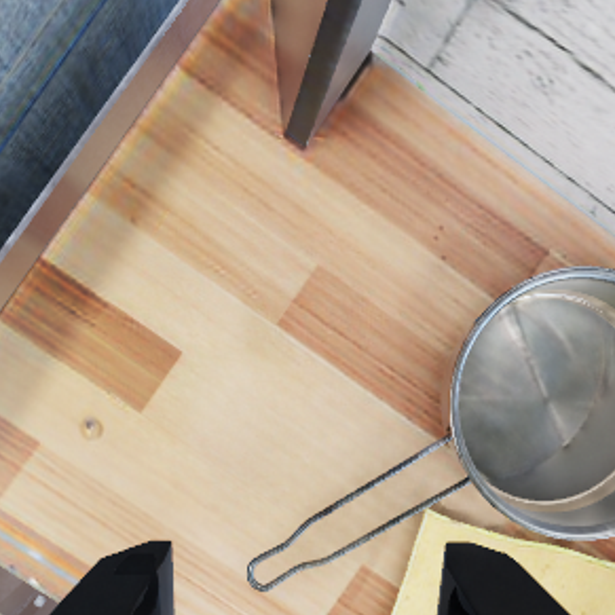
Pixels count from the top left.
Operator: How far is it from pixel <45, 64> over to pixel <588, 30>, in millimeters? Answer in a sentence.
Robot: The distance from pixel <45, 64> to pixel <588, 30> is 231mm.
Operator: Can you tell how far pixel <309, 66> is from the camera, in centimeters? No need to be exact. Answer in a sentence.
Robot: From where the picture was taken, pixel <309, 66> is about 20cm away.
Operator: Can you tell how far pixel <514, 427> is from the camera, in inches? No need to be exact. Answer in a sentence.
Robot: The distance from the camera to pixel <514, 427> is 10in.
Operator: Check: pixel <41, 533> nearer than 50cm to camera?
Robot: yes
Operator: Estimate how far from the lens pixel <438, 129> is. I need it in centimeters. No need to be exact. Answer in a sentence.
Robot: In this image, the depth of pixel <438, 129> is roughly 27cm.
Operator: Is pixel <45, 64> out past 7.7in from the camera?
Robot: yes
